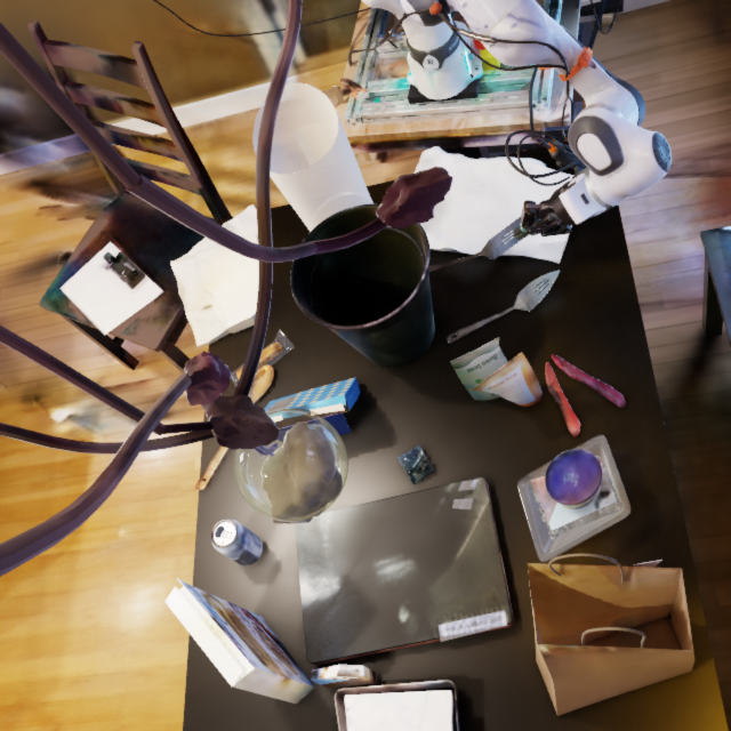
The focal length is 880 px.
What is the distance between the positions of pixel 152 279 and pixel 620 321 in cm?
143.7

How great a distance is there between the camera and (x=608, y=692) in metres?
1.429

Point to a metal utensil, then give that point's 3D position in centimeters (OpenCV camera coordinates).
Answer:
(495, 246), at (26.9, -24.8, 183.1)

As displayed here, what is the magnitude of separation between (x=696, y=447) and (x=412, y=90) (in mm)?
1191

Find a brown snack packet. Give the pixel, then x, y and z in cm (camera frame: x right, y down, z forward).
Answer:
(280, 344), at (-18.9, -4.7, 195.5)

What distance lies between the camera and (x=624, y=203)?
2.770 meters

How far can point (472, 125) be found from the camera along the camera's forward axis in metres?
2.119

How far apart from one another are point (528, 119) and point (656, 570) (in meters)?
1.185

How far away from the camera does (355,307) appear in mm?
1896

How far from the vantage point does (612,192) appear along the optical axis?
1.577 metres

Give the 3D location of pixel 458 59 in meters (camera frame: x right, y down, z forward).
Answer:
(0.216, -0.708, 2.042)

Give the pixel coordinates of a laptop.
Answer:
(347, 602)

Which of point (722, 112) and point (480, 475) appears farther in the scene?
point (722, 112)

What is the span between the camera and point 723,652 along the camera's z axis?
6.920 feet

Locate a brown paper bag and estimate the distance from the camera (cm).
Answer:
[601,615], 143.2 cm

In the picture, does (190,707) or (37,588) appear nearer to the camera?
(190,707)

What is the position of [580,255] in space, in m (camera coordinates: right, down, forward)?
(0.452, -0.231, 1.850)

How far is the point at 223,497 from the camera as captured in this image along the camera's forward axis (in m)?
1.844

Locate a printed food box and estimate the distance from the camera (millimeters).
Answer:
[239,637], 1433 millimeters

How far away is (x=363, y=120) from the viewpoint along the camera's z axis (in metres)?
2.215

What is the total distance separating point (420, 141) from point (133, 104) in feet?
2.614

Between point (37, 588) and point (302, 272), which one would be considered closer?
point (302, 272)
